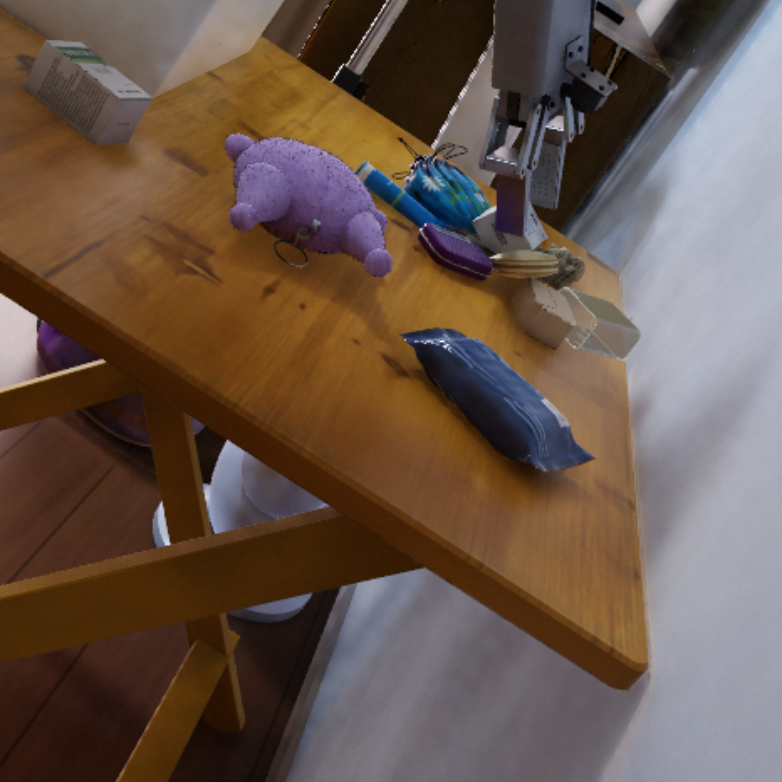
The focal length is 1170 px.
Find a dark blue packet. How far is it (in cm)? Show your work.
Position in the image: (474, 393)
Edges: (424, 329), (565, 469)
Span in pixels = √((565 - 424)² + (469 - 329)²) = 199 px
Real span ≈ 11.6 cm
Distance = focal length × real span / span in pixels = 1170 × 11.6 / 199 = 68.2 cm
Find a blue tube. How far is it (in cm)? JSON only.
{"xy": [411, 205], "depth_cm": 91.2}
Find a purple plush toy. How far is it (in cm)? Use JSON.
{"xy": [284, 170], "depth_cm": 70.2}
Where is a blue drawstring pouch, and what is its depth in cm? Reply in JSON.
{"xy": [438, 182], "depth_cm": 93.4}
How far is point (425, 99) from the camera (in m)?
1.669
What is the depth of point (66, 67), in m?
0.688
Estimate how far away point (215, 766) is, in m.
1.218
